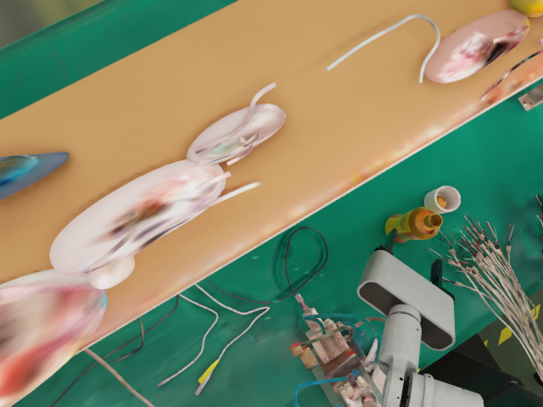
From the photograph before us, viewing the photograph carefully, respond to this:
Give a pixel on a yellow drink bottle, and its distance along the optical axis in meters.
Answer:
(413, 227), 0.778 meters

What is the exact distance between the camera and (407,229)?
796 millimetres

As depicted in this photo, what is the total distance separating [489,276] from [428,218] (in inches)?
12.69

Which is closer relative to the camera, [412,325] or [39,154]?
[39,154]

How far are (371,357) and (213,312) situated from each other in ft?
1.24

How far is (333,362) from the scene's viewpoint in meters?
0.77

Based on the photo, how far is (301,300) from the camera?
81.7cm

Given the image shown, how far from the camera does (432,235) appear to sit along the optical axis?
77.7 cm

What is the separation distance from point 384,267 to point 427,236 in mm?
229

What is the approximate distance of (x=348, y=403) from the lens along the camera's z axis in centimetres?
67.1

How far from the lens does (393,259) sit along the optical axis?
2.053 ft

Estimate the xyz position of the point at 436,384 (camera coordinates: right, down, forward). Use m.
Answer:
(0.198, 0.217, 0.445)

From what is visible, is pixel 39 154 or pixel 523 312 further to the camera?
pixel 523 312

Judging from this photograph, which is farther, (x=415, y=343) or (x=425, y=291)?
(x=425, y=291)

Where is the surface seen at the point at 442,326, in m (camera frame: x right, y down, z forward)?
(0.257, 0.186, 0.559)

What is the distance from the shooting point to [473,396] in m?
0.43

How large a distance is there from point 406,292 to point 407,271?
0.05 meters

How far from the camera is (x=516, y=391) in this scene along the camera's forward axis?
2.432 ft
